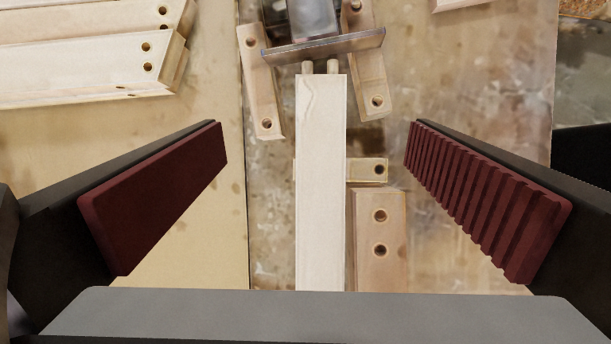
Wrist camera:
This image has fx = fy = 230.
What is the depth value of the metal press ram at (304, 21)? Answer: 181 mm
Depth reading at the pale wooden slat at (323, 179)? Answer: 198 mm
distance camera the wooden block at (367, 84) Answer: 215 mm
what depth is pixel (134, 68) at Answer: 209 mm
Say the depth of pixel (39, 76). Answer: 213 mm
Which has more distance from the camera: pixel (364, 170) or pixel (247, 252)? Answer: Pixel (247, 252)
Tell me the distance from the viewpoint to pixel (304, 211). Answer: 200 mm
the depth at pixel (252, 34)? Answer: 215 mm
